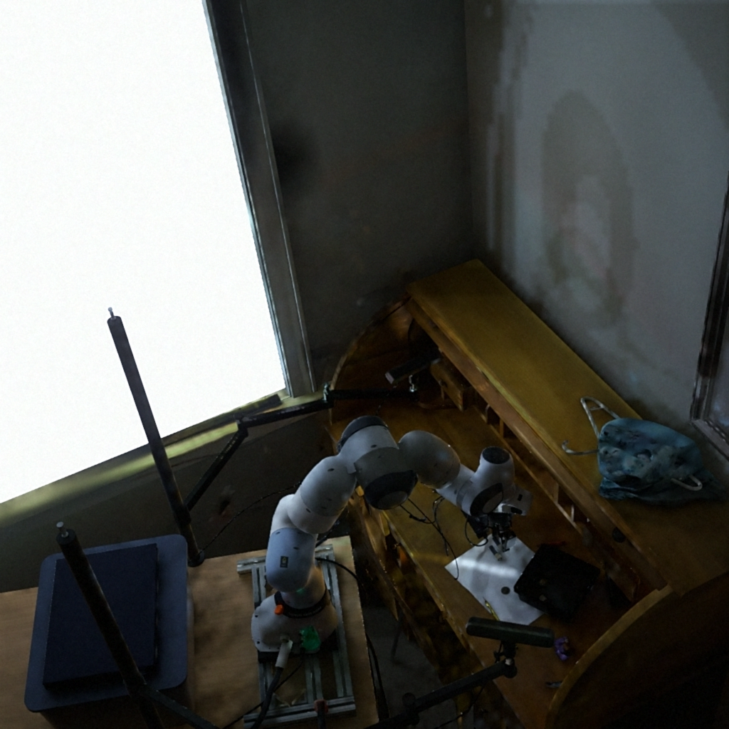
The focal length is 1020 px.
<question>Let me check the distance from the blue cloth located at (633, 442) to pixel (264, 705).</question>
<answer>about 1.08 m</answer>
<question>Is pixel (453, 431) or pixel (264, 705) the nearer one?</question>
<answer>pixel (264, 705)</answer>
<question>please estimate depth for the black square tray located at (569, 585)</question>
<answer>about 2.68 m</answer>
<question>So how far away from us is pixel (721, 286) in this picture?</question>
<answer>about 2.05 m</answer>
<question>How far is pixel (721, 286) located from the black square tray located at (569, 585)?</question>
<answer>about 0.99 m</answer>
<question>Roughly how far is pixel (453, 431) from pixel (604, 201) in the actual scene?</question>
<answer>about 1.00 m</answer>
